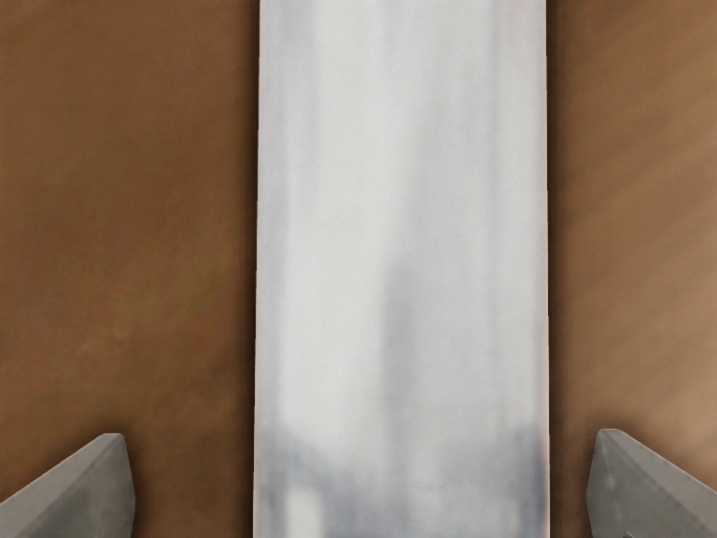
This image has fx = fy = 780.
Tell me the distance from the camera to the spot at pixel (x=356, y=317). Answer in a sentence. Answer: That's 4.2 inches.
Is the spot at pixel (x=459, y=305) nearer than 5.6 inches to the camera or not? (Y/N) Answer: Y
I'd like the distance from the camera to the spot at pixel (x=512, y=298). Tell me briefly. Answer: 4.3 inches, roughly.
